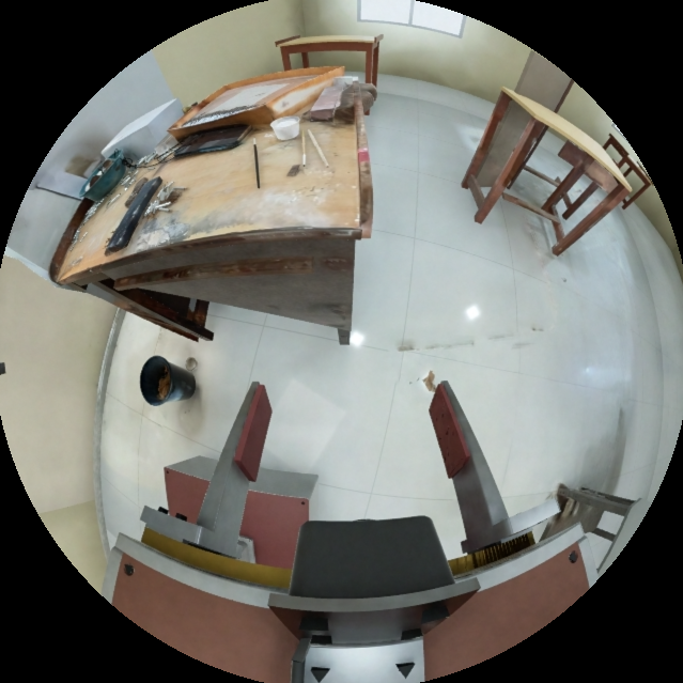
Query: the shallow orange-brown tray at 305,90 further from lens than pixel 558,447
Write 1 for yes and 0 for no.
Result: 0
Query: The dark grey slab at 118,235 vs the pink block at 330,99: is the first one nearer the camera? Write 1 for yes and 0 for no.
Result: 1
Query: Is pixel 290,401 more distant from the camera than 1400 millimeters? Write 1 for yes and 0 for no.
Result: 0
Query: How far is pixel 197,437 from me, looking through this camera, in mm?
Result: Looks like 968 millimeters.
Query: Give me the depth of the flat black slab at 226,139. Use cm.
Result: 30.8 centimeters.
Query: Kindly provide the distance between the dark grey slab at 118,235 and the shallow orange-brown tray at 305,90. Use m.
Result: About 0.466 meters.
